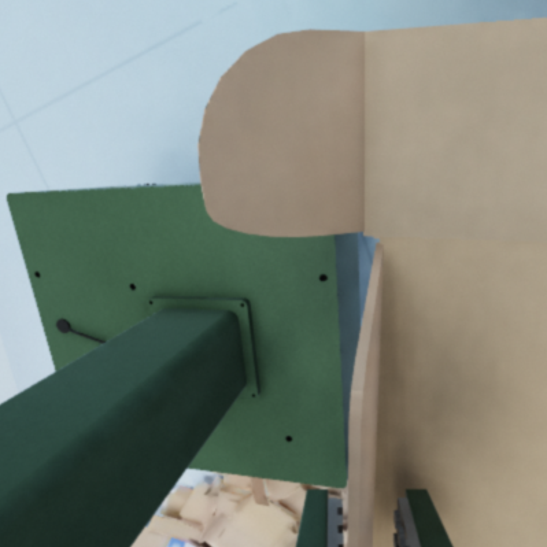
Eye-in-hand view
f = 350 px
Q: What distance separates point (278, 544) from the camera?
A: Close to 1080 mm.
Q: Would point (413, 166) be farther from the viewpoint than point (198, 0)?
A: No.
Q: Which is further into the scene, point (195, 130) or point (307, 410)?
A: point (195, 130)
